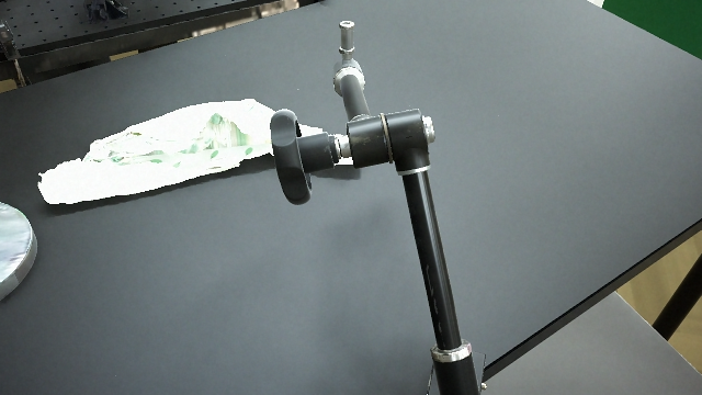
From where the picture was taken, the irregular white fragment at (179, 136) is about 81.4 centimeters away.
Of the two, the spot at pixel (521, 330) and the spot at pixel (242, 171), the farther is the spot at pixel (242, 171).
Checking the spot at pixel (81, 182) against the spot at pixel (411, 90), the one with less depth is the spot at pixel (81, 182).
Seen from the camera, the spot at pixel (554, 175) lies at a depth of 79.8 centimeters.
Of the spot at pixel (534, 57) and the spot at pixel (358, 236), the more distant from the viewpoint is the spot at pixel (534, 57).
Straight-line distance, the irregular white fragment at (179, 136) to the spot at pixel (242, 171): 10.6 centimeters.
